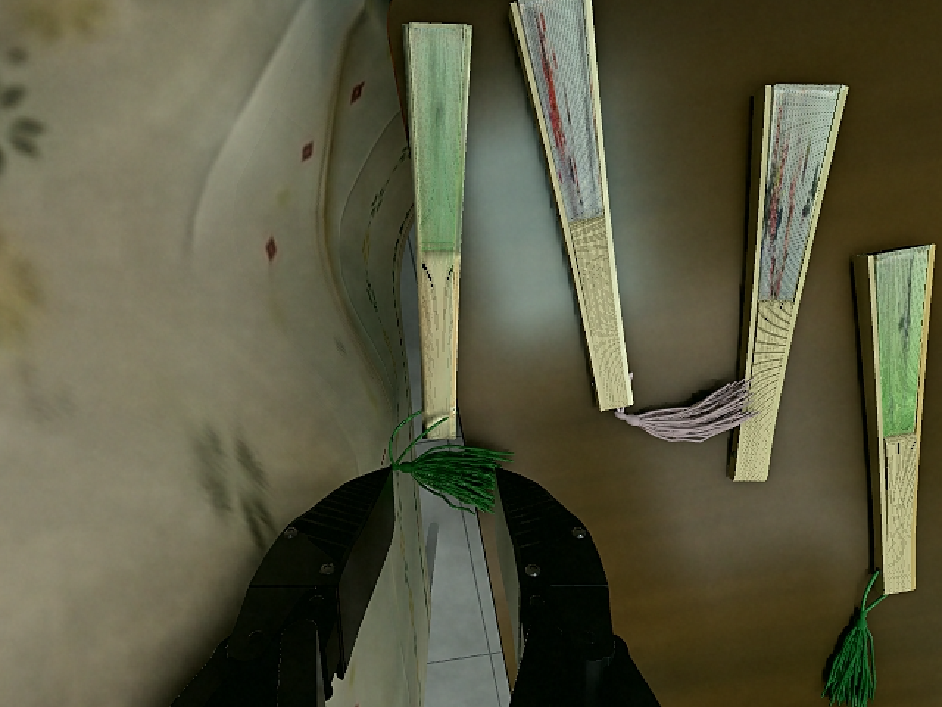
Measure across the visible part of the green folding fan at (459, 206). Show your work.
Actual span ≈ 24.7 cm
Edge pixels: (450, 505), (465, 23)
Apparent span = √((465 - 450)² + (505 - 23)²) = 482 px
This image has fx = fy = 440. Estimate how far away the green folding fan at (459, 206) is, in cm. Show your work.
Depth = focal length × actual span / apparent span = 440 × 24.7 / 482 = 22.5 cm
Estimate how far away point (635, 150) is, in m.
0.231
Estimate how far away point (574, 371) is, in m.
0.253
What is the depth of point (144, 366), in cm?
15.1
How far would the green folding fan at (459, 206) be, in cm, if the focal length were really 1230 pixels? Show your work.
Depth = focal length × actual span / apparent span = 1230 × 24.7 / 482 = 63.0 cm
